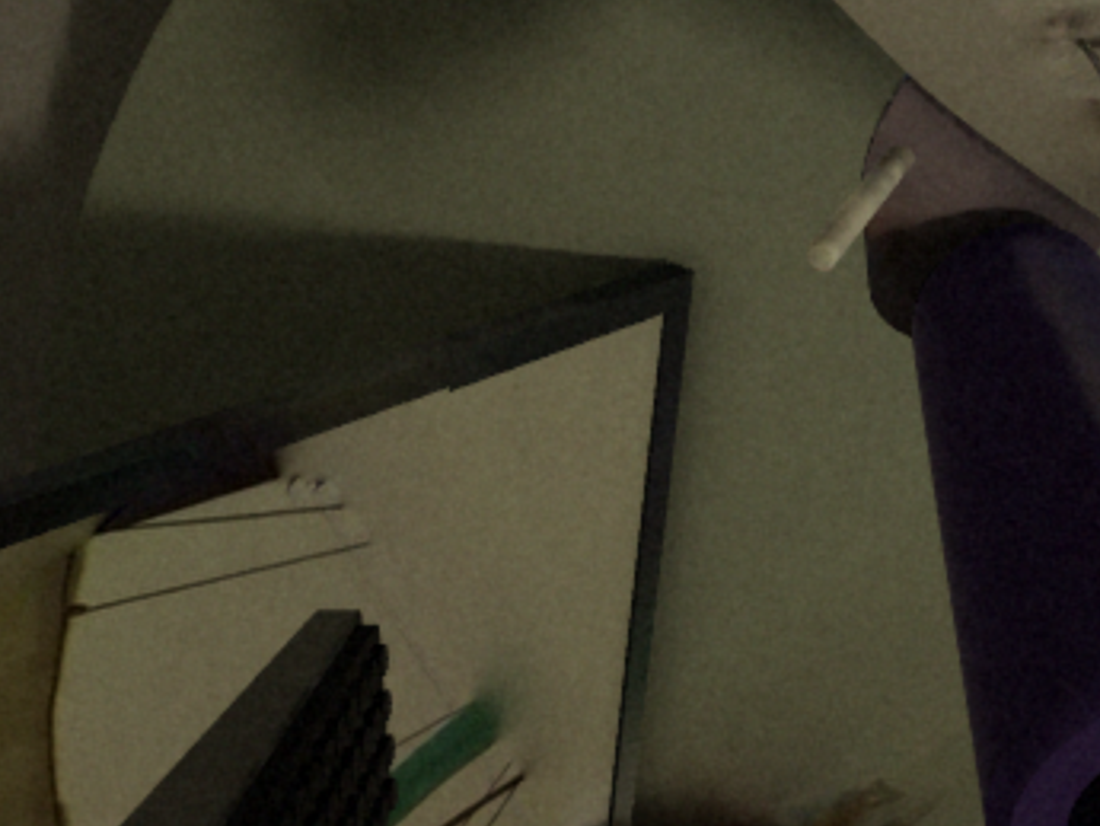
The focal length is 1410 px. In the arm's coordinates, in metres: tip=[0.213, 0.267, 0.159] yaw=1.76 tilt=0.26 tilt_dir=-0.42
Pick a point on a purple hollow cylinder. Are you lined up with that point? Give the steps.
Purple hollow cylinder: at (1098, 795)
Spot straight below the gripper: (900, 241)
Gap right in the picture: about 0.039 m
Gap up in the picture: about -0.059 m
Picture right, in the arm's axes = (cos(yaw), sin(yaw)) = (cos(1.76), sin(1.76)) = (-0.188, 0.982)
Picture up, in the arm's axes = (-sin(yaw), cos(yaw)) = (-0.982, -0.188)
Move = gap right * picture right + gap up * picture up = 0.039 * (-0.188, 0.982) + (-0.059) * (-0.982, -0.188) = (0.051, 0.049) m
Goal = tip + move = (0.213, 0.267) + (0.051, 0.049) = (0.264, 0.316) m
Length of the move = sqrt(0.051^2 + 0.049^2) = 0.071 m
Lined up (within 0.02 m)? 0.071 >= 0.02, so no
